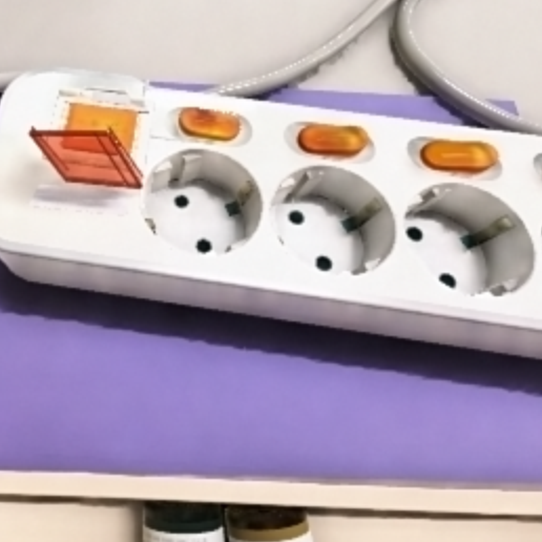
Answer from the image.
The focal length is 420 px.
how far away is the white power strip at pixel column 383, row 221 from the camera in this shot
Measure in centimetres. It's about 16.3 cm away.
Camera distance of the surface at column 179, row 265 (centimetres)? It's about 12.7 cm away.
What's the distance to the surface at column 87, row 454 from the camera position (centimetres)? 13.7 cm or so.
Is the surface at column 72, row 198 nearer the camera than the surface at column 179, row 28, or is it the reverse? The surface at column 72, row 198 sits closer.
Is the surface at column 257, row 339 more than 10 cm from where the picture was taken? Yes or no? Yes.
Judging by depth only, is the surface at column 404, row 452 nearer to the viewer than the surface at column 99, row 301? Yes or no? No.
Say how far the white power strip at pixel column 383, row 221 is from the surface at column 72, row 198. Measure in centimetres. Around 10.3 cm, point to point.
